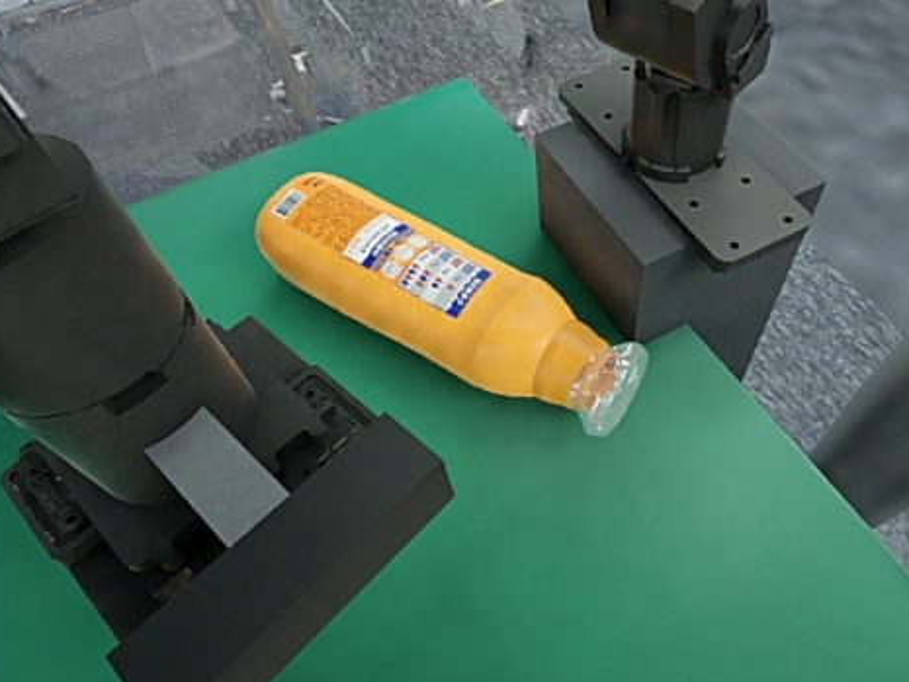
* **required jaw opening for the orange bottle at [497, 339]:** 0.08 meters
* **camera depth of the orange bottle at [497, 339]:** 0.40 meters
